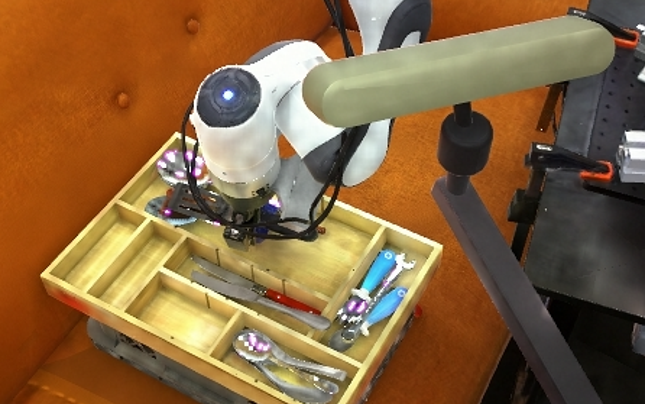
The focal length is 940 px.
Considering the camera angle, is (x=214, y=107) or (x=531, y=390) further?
(x=531, y=390)

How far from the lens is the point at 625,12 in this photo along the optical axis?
134.9 centimetres

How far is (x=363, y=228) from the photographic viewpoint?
51.96 inches

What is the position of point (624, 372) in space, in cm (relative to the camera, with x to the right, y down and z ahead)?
(58.7, 33.2, 181.6)

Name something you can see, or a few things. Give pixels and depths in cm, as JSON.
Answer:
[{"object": "round spoon", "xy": [255, 342], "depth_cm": 120.7}, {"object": "table knife", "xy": [317, 320], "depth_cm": 118.5}, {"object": "blue handled utensil", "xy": [382, 262], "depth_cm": 127.3}]

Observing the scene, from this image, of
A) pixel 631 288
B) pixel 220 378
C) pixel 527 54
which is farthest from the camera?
pixel 220 378

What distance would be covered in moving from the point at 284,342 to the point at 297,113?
1.091ft

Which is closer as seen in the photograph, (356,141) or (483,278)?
(483,278)

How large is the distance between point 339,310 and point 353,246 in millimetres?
109

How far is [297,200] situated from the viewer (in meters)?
1.124

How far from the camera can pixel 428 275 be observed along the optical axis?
1.257m

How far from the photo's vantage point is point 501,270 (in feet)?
1.756

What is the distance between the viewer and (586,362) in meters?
1.829

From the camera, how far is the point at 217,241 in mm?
1325

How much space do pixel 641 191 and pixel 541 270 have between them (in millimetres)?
173

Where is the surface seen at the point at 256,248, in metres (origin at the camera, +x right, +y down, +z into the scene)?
(-0.092, 0.064, 1.314)

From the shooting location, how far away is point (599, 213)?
1125mm

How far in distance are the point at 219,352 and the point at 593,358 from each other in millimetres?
932
